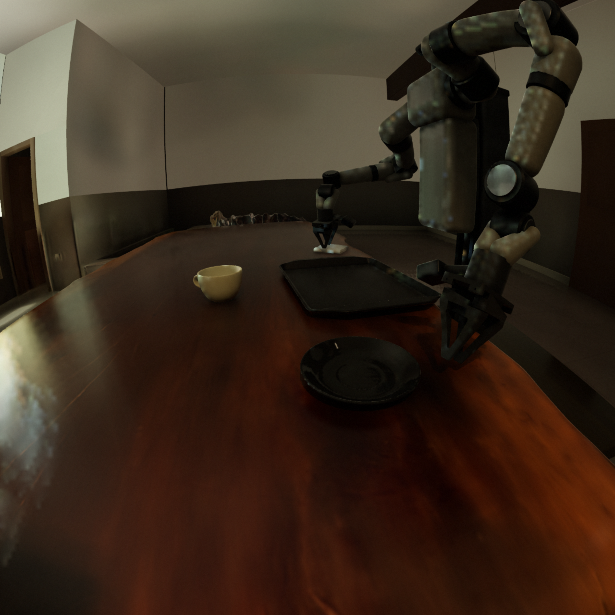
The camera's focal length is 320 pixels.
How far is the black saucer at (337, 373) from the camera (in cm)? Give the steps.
True span ≈ 15.2 cm
Edges: (300, 370), (420, 370)
Span in the image = 420 − 300 = 120 px
Depth = focal length × true span / span in the image = 320 × 15.2 / 120 = 40.5 cm
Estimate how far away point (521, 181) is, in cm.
30.3
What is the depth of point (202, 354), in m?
0.467
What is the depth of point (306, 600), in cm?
14.5
